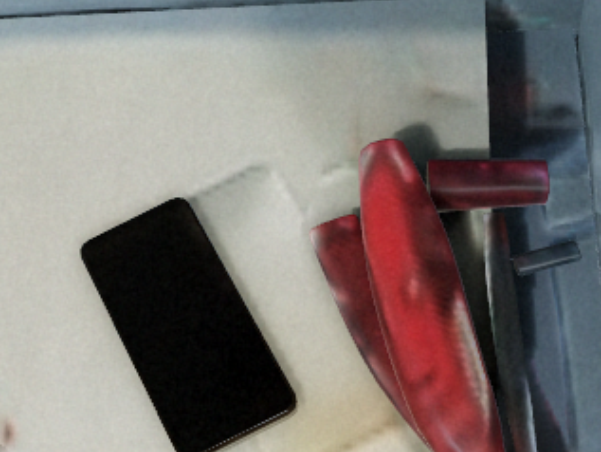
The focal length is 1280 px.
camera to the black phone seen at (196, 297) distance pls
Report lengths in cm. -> 68.7 cm
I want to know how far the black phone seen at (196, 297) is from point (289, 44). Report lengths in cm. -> 17.7 cm
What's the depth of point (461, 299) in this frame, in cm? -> 64.5 cm
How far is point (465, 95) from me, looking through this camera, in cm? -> 74.4 cm
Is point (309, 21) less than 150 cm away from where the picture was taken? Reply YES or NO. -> YES
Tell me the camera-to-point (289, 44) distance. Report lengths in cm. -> 77.5 cm
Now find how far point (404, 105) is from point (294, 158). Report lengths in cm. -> 7.0 cm
